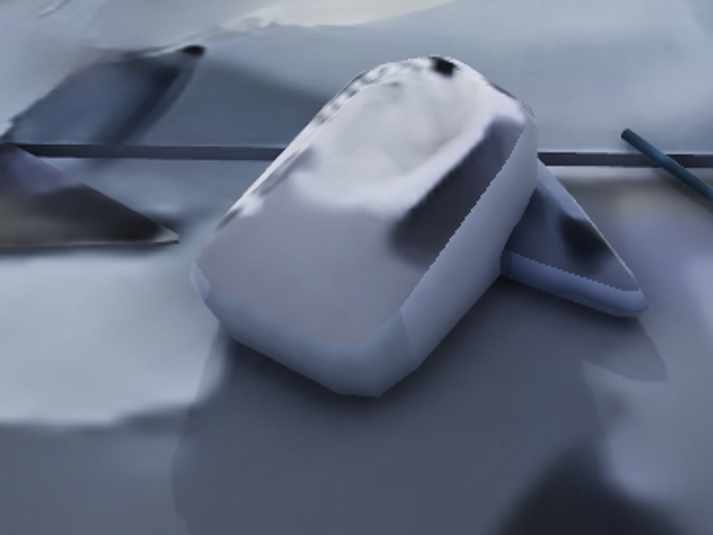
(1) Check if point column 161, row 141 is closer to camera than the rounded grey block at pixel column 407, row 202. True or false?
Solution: false
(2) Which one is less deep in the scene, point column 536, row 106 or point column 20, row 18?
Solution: point column 536, row 106
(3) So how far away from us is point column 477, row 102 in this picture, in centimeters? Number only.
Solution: 30.5
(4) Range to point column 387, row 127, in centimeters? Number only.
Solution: 30.1
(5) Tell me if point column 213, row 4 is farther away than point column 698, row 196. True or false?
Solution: true
